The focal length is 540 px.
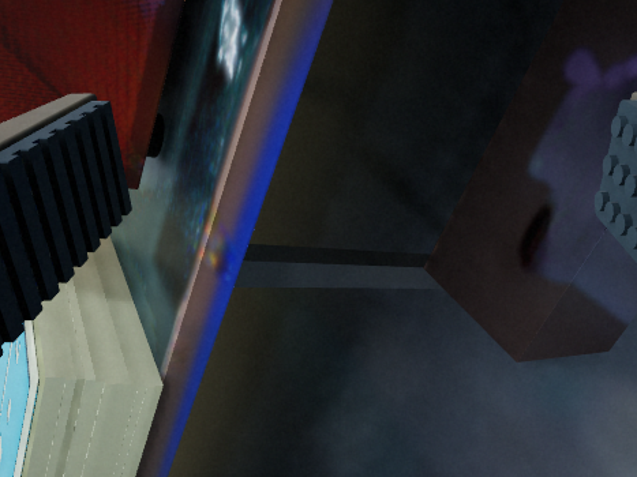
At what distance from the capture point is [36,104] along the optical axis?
0.777 feet

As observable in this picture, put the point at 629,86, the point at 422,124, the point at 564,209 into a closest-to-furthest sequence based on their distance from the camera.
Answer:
the point at 629,86
the point at 564,209
the point at 422,124

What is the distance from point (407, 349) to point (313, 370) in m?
0.363

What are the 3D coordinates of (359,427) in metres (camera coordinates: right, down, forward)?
(0.094, 0.434, 1.257)

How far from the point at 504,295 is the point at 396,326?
0.499 m

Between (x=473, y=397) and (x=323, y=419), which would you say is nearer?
(x=473, y=397)

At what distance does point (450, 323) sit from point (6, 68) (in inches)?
36.98

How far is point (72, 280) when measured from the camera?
29.8 centimetres

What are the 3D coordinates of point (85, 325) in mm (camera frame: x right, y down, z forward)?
(-115, 43, 270)

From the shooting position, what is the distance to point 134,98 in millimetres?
254

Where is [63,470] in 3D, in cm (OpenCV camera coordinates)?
(-12.1, 11.0, 26.2)

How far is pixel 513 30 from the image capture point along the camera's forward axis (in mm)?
966

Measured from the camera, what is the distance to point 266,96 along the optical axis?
209mm

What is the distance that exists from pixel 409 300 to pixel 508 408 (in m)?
0.297

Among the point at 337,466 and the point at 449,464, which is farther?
the point at 337,466

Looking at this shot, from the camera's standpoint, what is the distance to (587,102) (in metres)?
0.615

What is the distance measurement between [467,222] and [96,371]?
0.595m

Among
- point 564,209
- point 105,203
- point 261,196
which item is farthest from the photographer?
point 564,209

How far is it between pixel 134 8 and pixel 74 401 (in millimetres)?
173

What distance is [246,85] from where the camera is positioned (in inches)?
8.18

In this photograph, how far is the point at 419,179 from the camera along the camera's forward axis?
114.1cm

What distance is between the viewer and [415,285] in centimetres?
83.9

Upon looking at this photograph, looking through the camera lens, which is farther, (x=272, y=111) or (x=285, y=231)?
(x=285, y=231)
